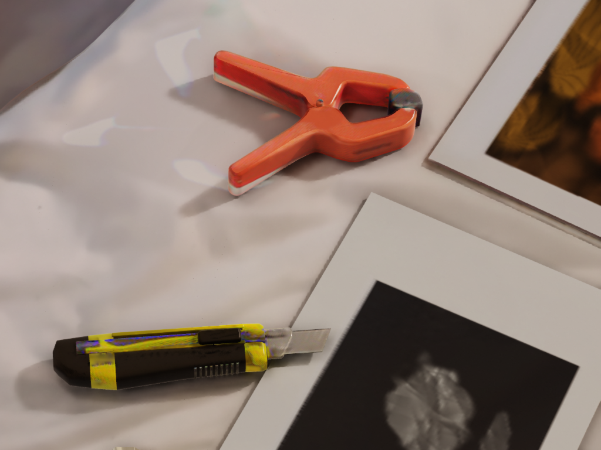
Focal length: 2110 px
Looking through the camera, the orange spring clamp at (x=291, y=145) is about 1.45 metres away.
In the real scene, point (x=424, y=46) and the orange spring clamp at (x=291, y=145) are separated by 0.15 metres, point to point.
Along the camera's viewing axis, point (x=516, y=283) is 1.41 metres out.
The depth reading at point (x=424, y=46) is 1.54 metres.
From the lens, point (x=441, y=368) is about 1.37 metres away.
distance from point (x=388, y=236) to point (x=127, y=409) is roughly 0.22 metres
